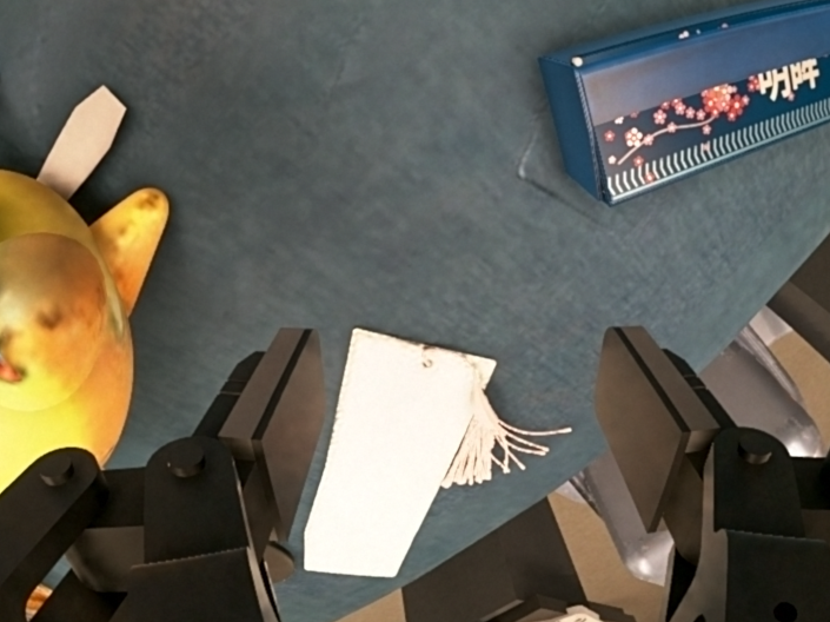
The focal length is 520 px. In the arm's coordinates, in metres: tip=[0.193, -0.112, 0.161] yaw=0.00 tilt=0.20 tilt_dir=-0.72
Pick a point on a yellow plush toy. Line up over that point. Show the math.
Yellow plush toy: at (22, 277)
Going straight down, the gripper lands at: (405, 187)
Error right in the image: about -0.107 m
Error up in the image: about 0.017 m (as if seen from straight overhead; perspective puts the point's pixel below the landing spot)
Image right, in the arm's axes = (cos(yaw), sin(yaw)) = (cos(0.00), sin(0.00)) = (1.000, 0.000)
Image up, in the arm's axes = (-sin(yaw), cos(yaw)) = (0.000, 1.000)
Move = error right * image right + error up * image up = -0.107 * (1.000, 0.000) + 0.017 * (0.000, 1.000) = (-0.107, 0.017) m
New position = tip + move = (0.193, -0.112) + (-0.107, 0.017) = (0.086, -0.095) m
Distance to move = sqrt((-0.107)^2 + 0.017^2) = 0.108 m
Lined up before moving (within 0.02 m)? 0.108 >= 0.02, so no
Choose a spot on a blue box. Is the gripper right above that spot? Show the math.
Blue box: at (664, 121)
Going straight down, the gripper lands at: (405, 187)
Error right in the image: about 0.087 m
Error up in the image: about 0.034 m
Image right, in the arm's axes = (cos(yaw), sin(yaw)) = (cos(0.00), sin(0.00)) = (1.000, 0.000)
Image up, in the arm's axes = (-sin(yaw), cos(yaw)) = (0.000, 1.000)
Move = error right * image right + error up * image up = 0.087 * (1.000, 0.000) + 0.034 * (0.000, 1.000) = (0.087, 0.034) m
New position = tip + move = (0.193, -0.112) + (0.087, 0.034) = (0.280, -0.078) m
Distance to move = sqrt(0.087^2 + 0.034^2) = 0.093 m
Lined up (within 0.02 m)? 0.093 >= 0.02, so no
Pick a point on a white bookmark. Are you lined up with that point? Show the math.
White bookmark: at (384, 407)
Going straight down, the gripper lands at: (405, 187)
Error right in the image: about -0.014 m
Error up in the image: about -0.111 m
Image right, in the arm's axes = (cos(yaw), sin(yaw)) = (cos(0.00), sin(0.00)) = (1.000, 0.000)
Image up, in the arm's axes = (-sin(yaw), cos(yaw)) = (0.000, 1.000)
Move = error right * image right + error up * image up = -0.014 * (1.000, 0.000) + (-0.111) * (0.000, 1.000) = (-0.014, -0.111) m
New position = tip + move = (0.193, -0.112) + (-0.014, -0.111) = (0.179, -0.223) m
Distance to move = sqrt((-0.014)^2 + (-0.111)^2) = 0.112 m
Lined up (within 0.02 m)? 0.112 >= 0.02, so no
